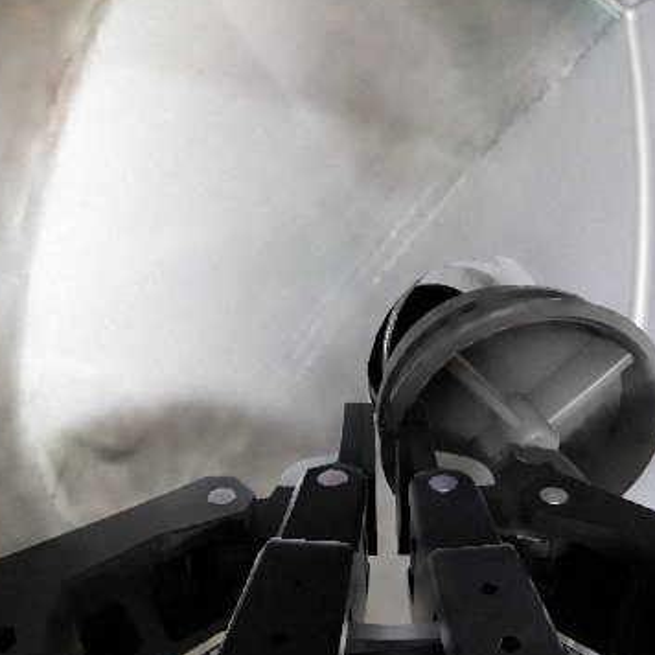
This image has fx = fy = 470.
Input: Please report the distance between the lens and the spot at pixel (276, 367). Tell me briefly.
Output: 17.0 cm or so.
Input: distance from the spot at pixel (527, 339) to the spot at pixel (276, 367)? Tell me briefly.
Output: About 9.0 cm.
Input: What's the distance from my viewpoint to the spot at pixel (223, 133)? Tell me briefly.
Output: 15.7 cm from the camera.
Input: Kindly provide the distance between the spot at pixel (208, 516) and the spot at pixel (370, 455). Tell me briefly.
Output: Looks like 3.7 cm.
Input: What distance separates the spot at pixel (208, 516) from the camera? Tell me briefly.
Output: The spot at pixel (208, 516) sits about 6.9 cm away.
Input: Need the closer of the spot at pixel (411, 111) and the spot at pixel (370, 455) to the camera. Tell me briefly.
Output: The spot at pixel (370, 455) is nearer.
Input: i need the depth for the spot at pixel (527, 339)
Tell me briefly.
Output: Roughly 11.4 cm.
